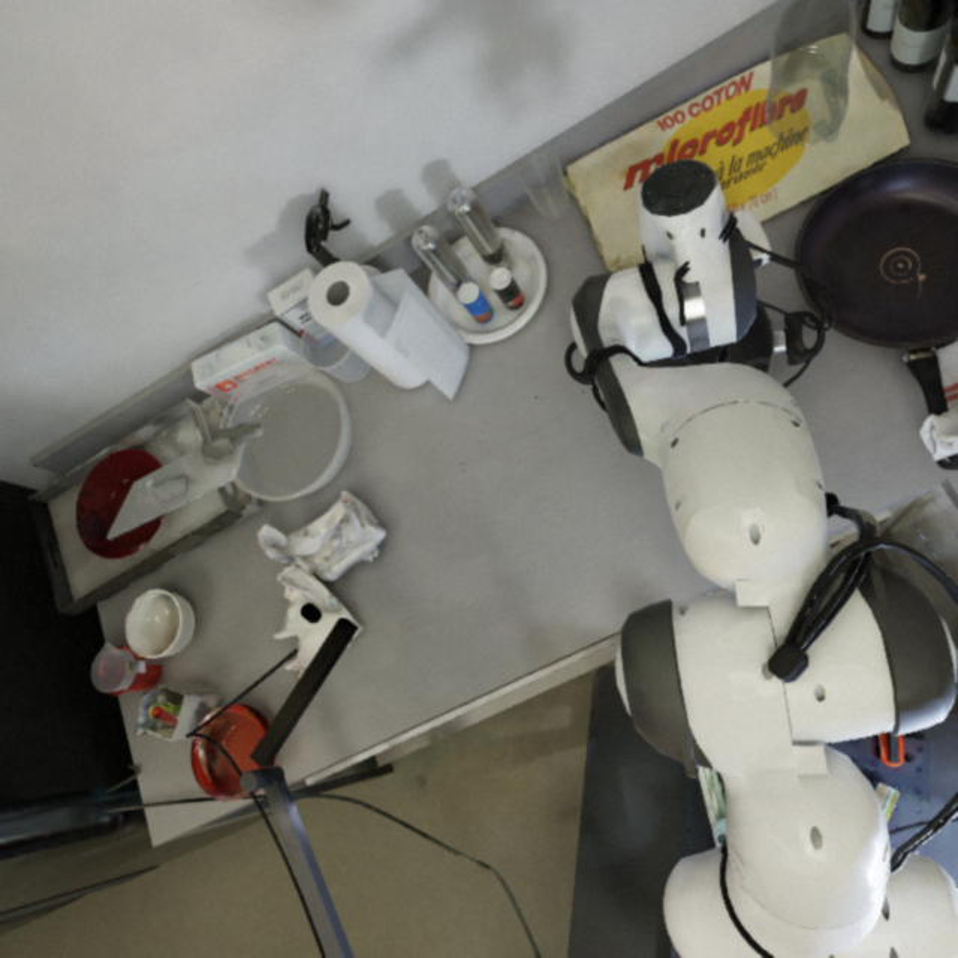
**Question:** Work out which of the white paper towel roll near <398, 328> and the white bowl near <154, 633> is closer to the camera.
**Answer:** The white paper towel roll

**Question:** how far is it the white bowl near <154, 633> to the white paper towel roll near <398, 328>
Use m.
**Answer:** Approx. 0.79 metres

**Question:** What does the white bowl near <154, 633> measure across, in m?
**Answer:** Approx. 0.14 metres

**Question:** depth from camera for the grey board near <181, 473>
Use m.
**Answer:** Approx. 1.46 metres

